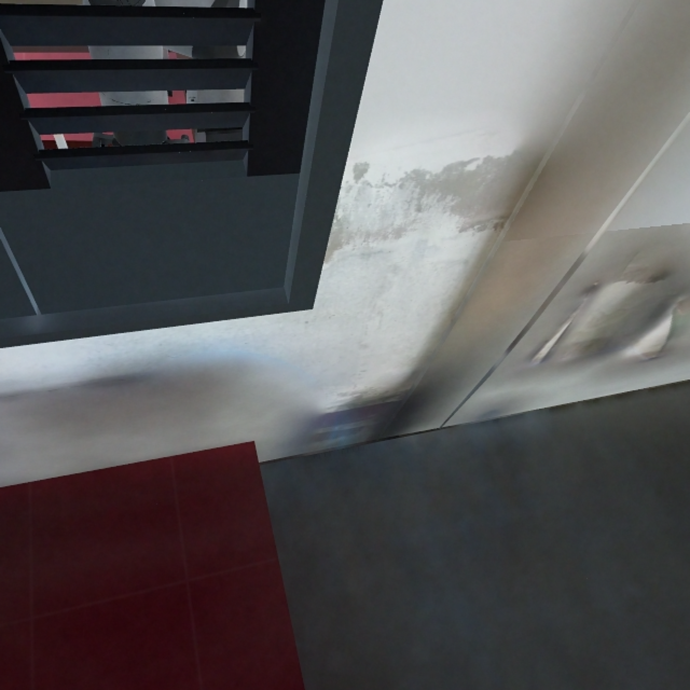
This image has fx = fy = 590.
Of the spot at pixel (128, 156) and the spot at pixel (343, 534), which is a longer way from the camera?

The spot at pixel (343, 534).

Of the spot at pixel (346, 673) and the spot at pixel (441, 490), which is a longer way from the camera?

The spot at pixel (441, 490).

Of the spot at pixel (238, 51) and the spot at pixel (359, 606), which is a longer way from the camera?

The spot at pixel (359, 606).

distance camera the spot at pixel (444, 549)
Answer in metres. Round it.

1.5 m.

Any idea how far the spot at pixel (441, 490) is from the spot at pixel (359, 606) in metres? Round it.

0.4 m.

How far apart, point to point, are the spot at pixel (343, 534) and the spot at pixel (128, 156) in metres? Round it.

1.1 m.

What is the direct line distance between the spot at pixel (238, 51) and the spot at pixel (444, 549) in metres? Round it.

1.2 m.

